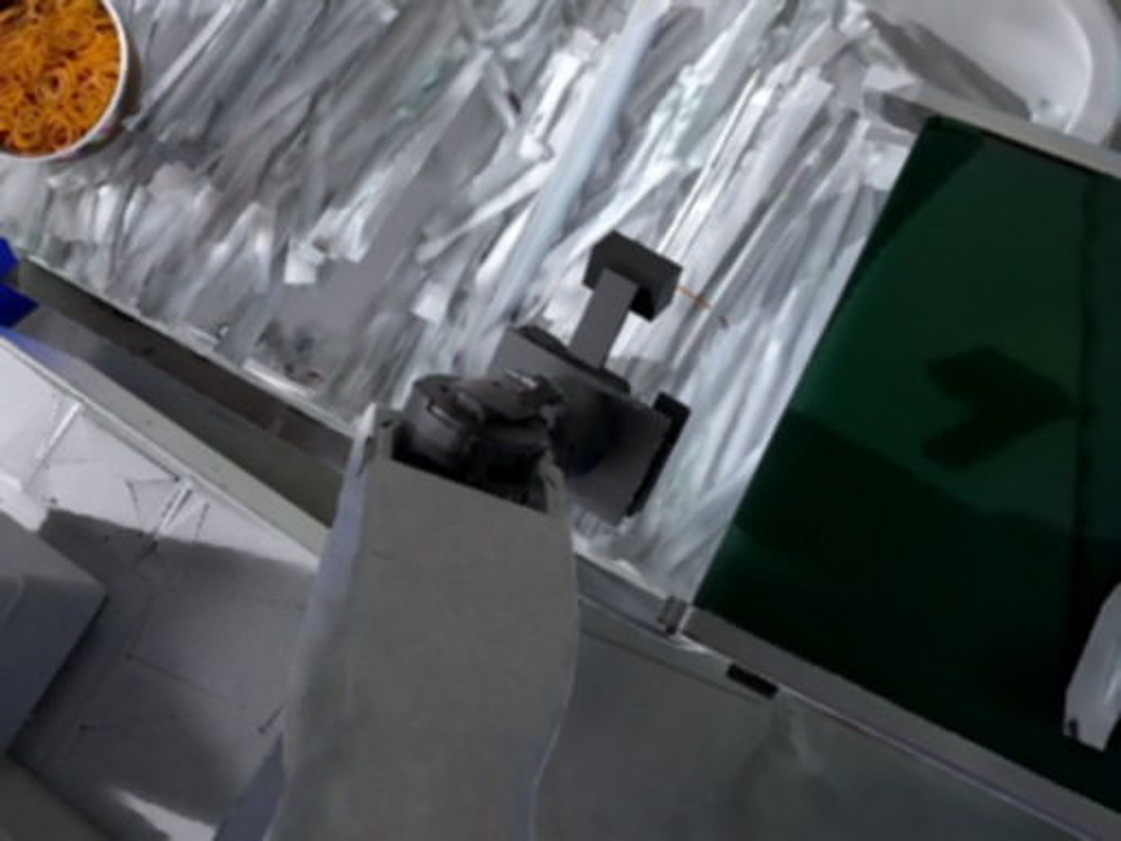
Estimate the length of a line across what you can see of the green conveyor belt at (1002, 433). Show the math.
Real size ≈ 36.3 cm
Edges: (884, 737), (1112, 150)
Apparent size = √((1112 − 884)² + (737 − 150)²) = 630 px
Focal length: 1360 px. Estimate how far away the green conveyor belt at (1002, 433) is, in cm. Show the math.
Depth = focal length × real size / apparent size = 1360 × 36.3 / 630 = 78.4 cm
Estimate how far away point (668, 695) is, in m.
1.239
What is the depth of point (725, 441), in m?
0.902
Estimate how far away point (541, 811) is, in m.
1.242
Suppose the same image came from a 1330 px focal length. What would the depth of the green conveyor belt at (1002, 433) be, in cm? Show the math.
Depth = focal length × real size / apparent size = 1330 × 36.3 / 630 = 76.6 cm
